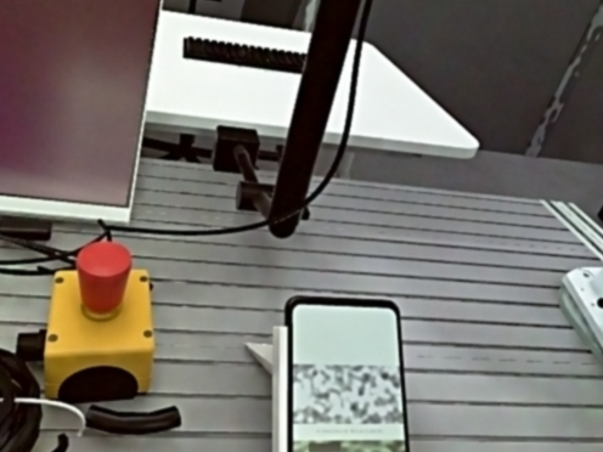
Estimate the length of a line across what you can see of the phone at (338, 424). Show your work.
True span ≈ 8.0 cm
Opposite edges: (287, 425), (408, 424)
Span in the image = √((408 − 287)² + (425 − 424)²) = 121 px
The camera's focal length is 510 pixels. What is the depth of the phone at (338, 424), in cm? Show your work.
Distance = focal length × true span / span in the image = 510 × 8.0 / 121 = 33.7 cm
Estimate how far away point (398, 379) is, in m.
0.331
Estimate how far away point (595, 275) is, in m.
0.566
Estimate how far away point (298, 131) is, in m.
0.370
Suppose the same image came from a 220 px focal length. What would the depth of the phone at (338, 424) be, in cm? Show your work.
Distance = focal length × true span / span in the image = 220 × 8.0 / 121 = 14.5 cm
